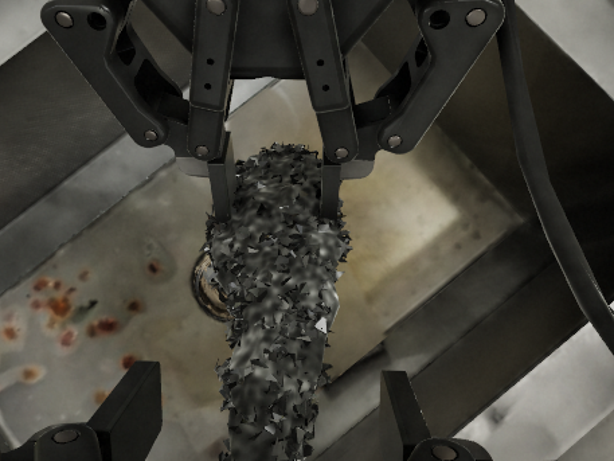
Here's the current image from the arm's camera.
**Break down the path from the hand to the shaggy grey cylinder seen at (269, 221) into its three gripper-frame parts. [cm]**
left 0.6 cm, up 3.9 cm and forward 6.1 cm

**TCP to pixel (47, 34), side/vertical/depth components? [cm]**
left 19.3 cm, up 14.5 cm and forward 26.6 cm

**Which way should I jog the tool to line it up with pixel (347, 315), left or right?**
right

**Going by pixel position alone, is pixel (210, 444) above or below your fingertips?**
below

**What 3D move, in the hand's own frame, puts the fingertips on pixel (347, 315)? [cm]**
right 4.8 cm, down 12.6 cm and forward 41.1 cm

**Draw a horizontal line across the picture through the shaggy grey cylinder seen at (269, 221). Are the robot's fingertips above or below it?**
below

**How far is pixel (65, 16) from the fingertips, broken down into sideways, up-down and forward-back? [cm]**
left 6.3 cm, up 10.9 cm and forward 1.5 cm

